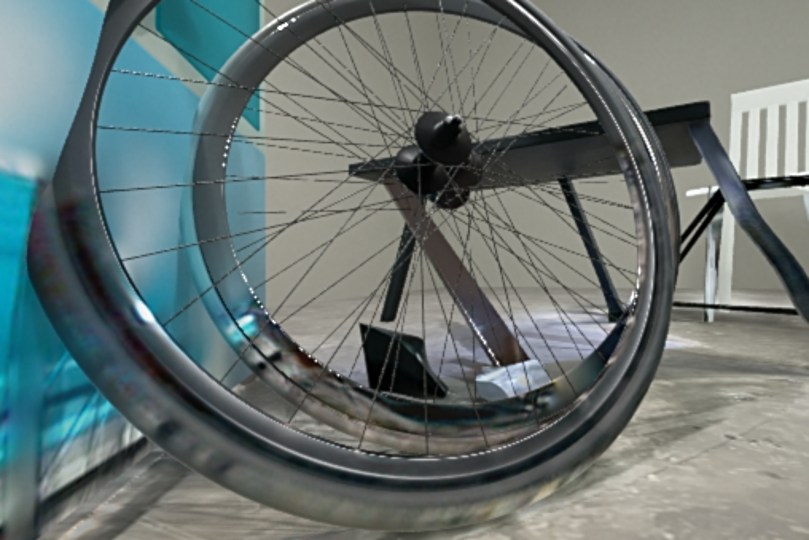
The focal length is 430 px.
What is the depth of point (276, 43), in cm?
56.5
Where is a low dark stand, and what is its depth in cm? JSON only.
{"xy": [688, 123], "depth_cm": 83.5}
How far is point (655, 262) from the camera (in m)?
0.520
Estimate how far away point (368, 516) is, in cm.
29.5
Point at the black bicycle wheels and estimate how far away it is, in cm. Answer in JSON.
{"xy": [75, 242], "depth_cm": 28.9}
